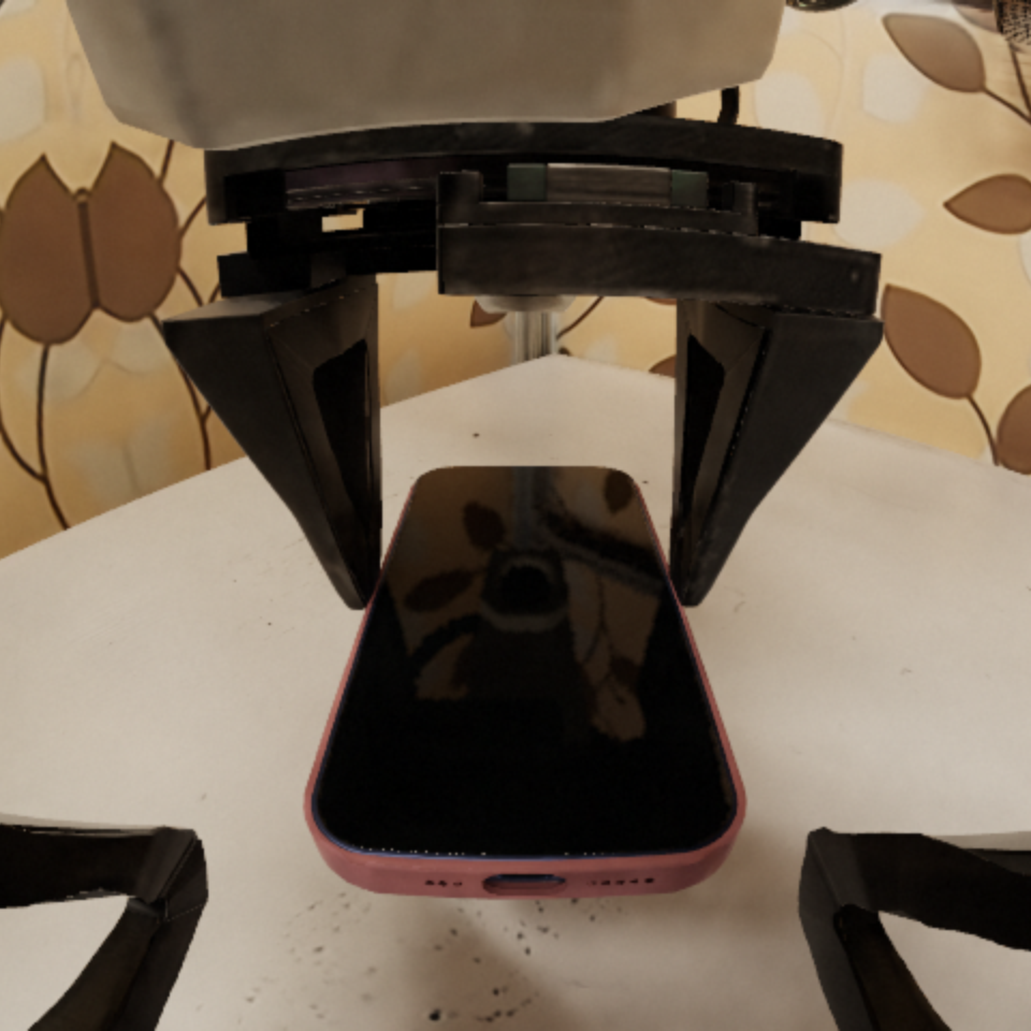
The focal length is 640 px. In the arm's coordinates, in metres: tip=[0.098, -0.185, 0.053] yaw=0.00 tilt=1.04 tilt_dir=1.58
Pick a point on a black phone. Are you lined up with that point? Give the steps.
Black phone: pixel (471, 707)
Going straight down, the gripper lands at: (513, 1029)
Gap right in the picture ≈ -0.005 m
Gap up in the picture ≈ 0.037 m
Picture right, in the arm's axes = (cos(yaw), sin(yaw)) = (cos(0.00), sin(0.00)) = (1.000, 0.000)
Picture up, in the arm's axes = (-sin(yaw), cos(yaw)) = (0.000, 1.000)
Move = gap right · picture right + gap up · picture up = -0.005 · (1.000, 0.000) + 0.037 · (0.000, 1.000) = (-0.005, 0.037) m
New position = tip + move = (0.098, -0.185) + (-0.005, 0.037) = (0.093, -0.148) m
Distance to move = √((-0.005)² + 0.037²) = 0.037 m
Lined up (within 0.02 m)? 0.037 ≥ 0.02, so no
